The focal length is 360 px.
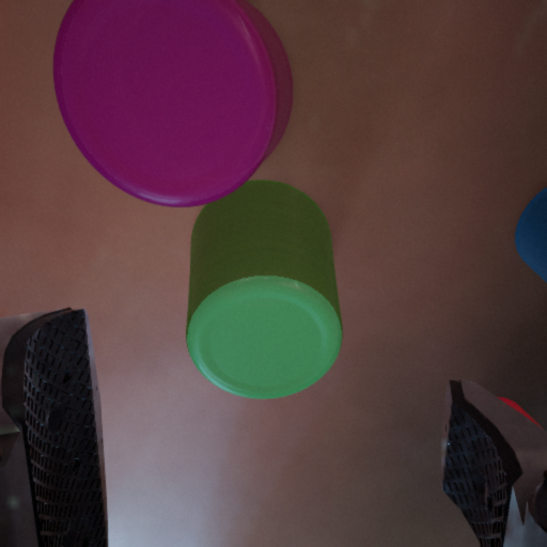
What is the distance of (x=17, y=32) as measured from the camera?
149mm

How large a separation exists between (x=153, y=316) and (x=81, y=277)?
0.045m

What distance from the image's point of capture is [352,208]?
19.1 centimetres

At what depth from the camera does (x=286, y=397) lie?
0.833 ft

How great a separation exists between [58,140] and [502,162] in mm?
219

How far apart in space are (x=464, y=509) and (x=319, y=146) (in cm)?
15.1

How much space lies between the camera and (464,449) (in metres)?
0.071

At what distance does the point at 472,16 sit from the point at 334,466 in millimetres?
302

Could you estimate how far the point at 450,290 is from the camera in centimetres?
21.7

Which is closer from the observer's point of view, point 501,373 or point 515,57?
point 515,57

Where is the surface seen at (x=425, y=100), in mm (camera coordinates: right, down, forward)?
(71, -81, 168)

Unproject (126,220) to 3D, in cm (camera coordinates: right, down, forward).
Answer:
(-7.7, -2.8, 18.9)

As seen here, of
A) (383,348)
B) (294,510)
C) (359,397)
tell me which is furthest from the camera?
(294,510)

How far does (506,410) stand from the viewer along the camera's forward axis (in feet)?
0.231

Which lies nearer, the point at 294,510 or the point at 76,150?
the point at 76,150

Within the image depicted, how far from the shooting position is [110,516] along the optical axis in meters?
0.311

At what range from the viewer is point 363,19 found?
0.152 metres
